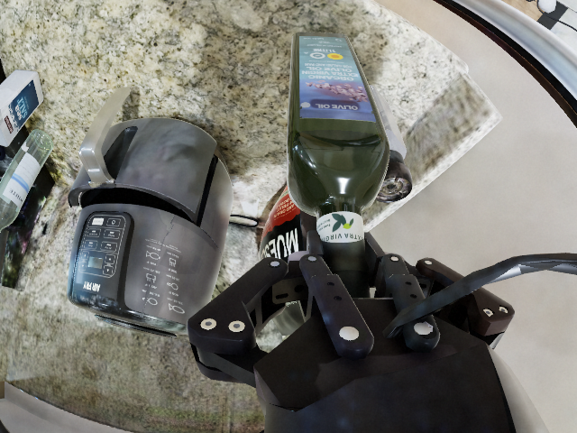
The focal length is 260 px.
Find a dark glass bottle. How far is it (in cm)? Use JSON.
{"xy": [337, 155], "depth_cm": 15.3}
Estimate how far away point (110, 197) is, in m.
0.414
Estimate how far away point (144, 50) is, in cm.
27.0
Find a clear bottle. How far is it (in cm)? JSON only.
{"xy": [37, 143], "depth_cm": 34.9}
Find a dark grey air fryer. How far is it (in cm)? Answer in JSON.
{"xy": [156, 292], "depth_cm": 28.5}
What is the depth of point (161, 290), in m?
0.291
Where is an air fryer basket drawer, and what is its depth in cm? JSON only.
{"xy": [181, 152], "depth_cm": 32.7}
